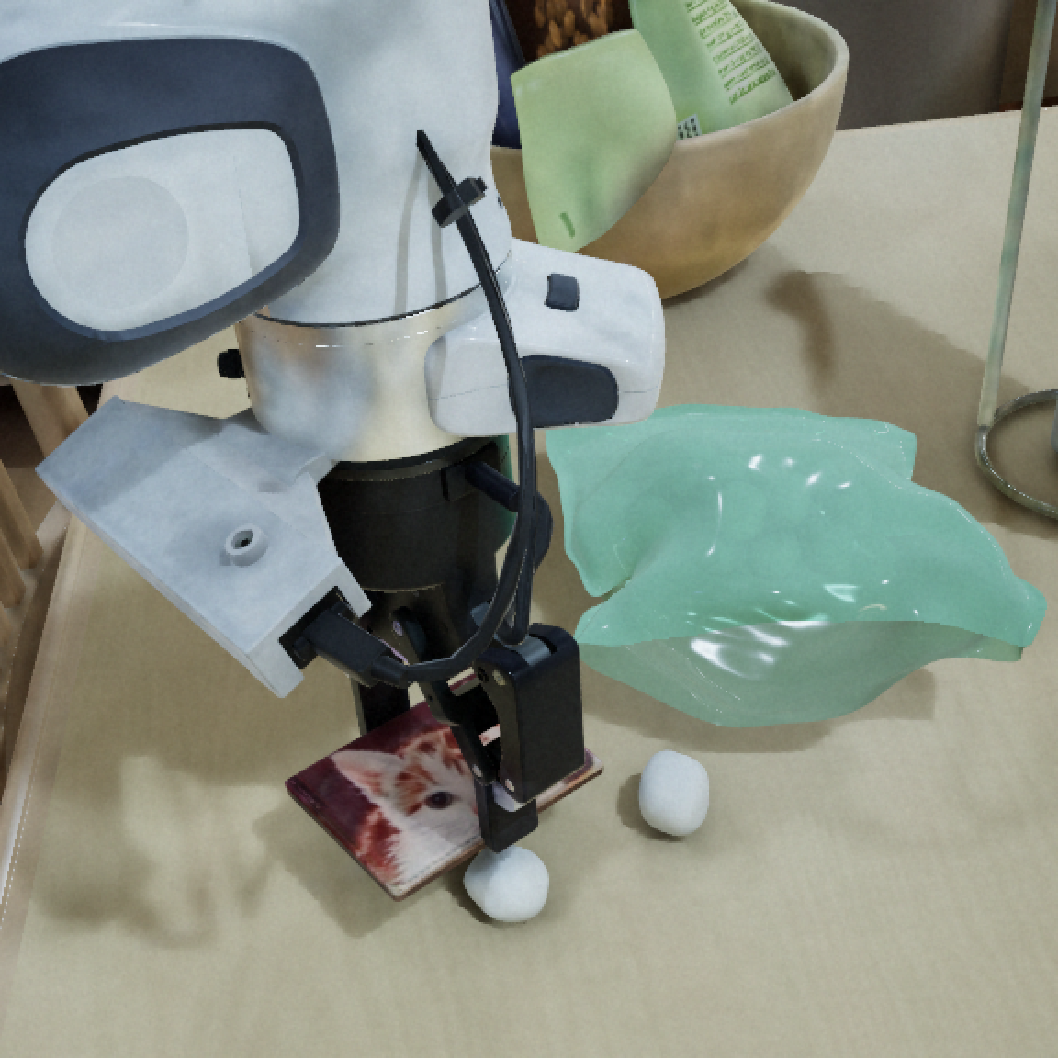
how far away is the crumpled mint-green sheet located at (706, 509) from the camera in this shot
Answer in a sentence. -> The crumpled mint-green sheet located at (706, 509) sits about 610 mm away.
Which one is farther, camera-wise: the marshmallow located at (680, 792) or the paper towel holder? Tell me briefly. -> Looks like the paper towel holder.
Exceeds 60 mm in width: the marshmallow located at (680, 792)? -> no
